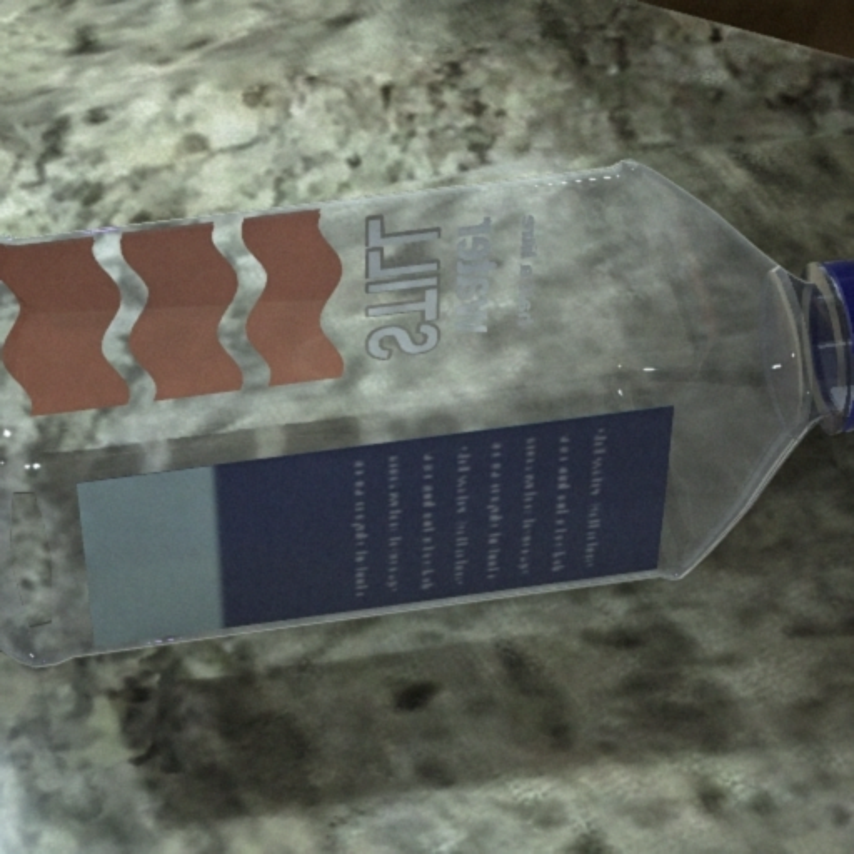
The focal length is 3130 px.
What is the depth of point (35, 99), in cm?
66.4
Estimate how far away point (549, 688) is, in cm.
56.2
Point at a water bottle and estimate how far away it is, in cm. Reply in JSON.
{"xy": [205, 346], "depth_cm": 53.6}
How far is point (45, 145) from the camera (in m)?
0.66
